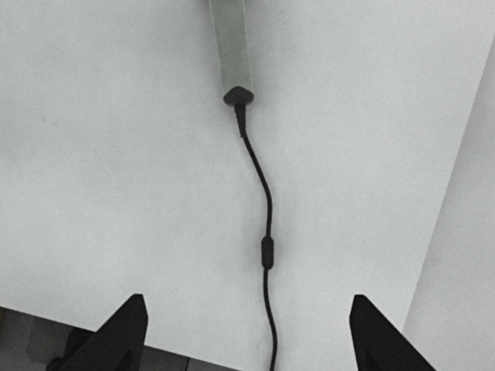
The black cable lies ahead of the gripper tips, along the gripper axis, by 15.8 centimeters.
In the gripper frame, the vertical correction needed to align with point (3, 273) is 17.3 centimeters down.
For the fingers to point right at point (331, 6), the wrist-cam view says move up.
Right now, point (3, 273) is 35.6 centimeters from the gripper tips.
